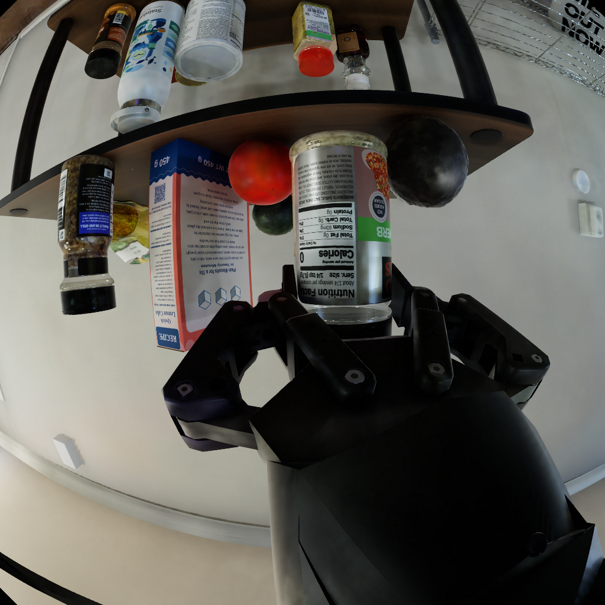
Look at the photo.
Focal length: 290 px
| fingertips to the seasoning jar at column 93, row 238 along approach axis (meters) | 0.04 |
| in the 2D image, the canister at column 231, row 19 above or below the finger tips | above |
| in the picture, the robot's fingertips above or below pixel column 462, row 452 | above |
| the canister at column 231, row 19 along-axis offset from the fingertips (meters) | 0.28 |
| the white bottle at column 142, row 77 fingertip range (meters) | 0.36 |
